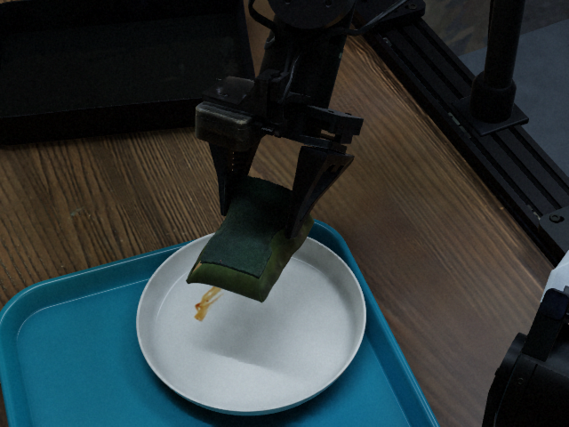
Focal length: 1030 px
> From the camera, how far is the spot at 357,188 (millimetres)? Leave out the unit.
951
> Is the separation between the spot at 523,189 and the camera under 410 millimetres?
no
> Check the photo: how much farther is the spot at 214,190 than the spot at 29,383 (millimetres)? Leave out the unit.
142
